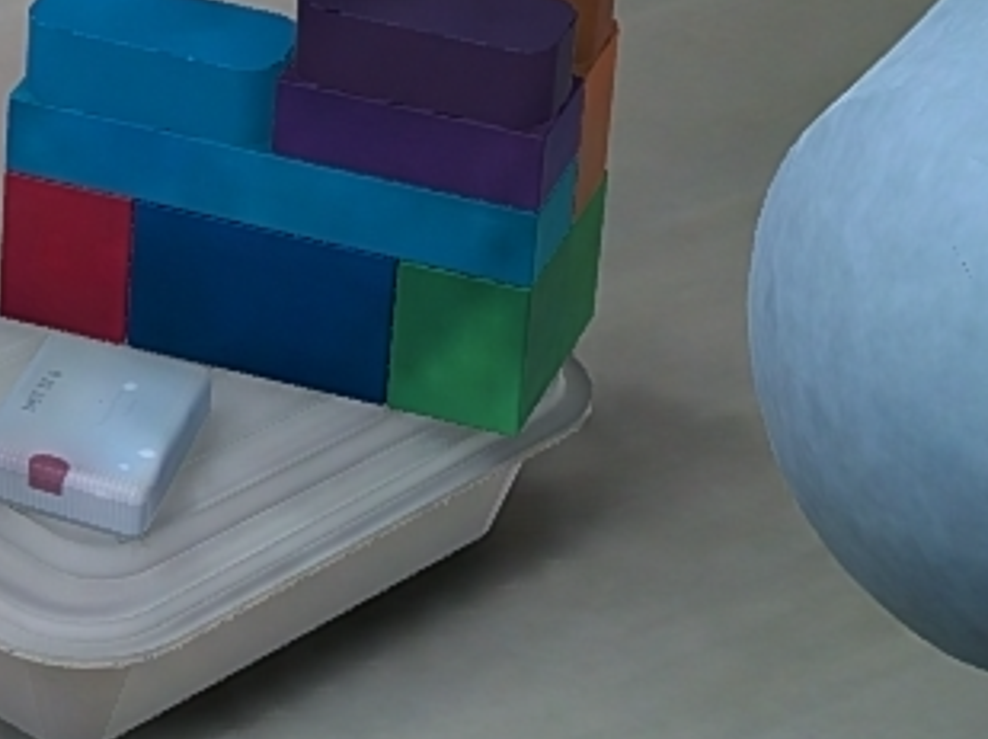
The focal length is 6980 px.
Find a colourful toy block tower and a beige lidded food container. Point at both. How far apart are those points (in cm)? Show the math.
Colourful toy block tower: pixel (231, 155), depth ≈ 156.5 cm
Beige lidded food container: pixel (23, 683), depth ≈ 153.9 cm
Offset across the image ≈ 12.6 cm
Depth offset = 156.5 - 153.9 = 2.6 cm
Straight-line distance = √(offset across the image² + depth offset²) = √(12.6² + 2.6²) = 12.9 cm
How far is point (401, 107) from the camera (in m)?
1.54
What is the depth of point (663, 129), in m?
1.81
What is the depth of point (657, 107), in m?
1.83
